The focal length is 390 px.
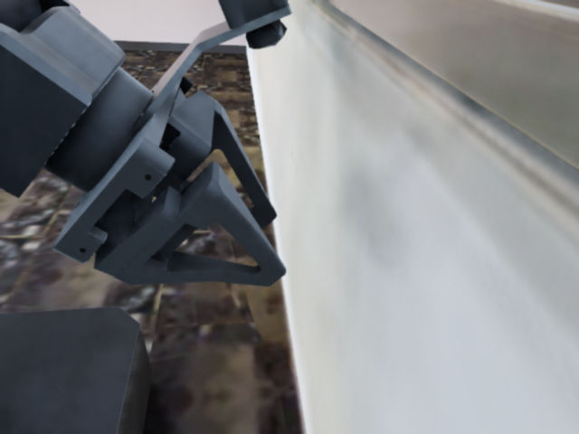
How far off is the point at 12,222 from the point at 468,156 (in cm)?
184.2

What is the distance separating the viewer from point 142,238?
161mm

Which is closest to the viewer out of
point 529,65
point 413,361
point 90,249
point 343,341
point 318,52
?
point 90,249

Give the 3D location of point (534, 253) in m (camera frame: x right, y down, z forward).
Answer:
(0.142, 0.021, 0.225)

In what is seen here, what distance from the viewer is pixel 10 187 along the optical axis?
15.1 cm

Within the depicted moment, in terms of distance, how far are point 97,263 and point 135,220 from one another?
25 mm

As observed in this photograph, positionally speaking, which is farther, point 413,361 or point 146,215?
point 413,361

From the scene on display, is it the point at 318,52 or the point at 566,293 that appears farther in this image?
the point at 318,52

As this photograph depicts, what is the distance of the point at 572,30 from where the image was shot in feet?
0.553

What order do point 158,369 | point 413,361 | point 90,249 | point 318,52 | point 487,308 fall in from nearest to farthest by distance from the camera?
point 90,249, point 487,308, point 413,361, point 318,52, point 158,369

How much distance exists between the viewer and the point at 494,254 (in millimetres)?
260

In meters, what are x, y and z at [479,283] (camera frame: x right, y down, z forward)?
(0.135, 0.047, 0.277)

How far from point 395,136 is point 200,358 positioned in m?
0.974

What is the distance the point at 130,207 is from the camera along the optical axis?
0.608 ft

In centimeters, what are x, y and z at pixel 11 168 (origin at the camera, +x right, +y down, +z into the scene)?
(-10.5, -1.8, 14.7)

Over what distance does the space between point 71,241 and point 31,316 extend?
991 millimetres

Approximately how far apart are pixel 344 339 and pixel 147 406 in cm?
68.4

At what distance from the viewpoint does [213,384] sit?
109.0 centimetres

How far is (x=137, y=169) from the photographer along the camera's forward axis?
5.49 inches

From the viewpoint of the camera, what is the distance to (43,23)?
0.139m

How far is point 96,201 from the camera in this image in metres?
0.145

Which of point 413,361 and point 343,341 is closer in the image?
point 413,361
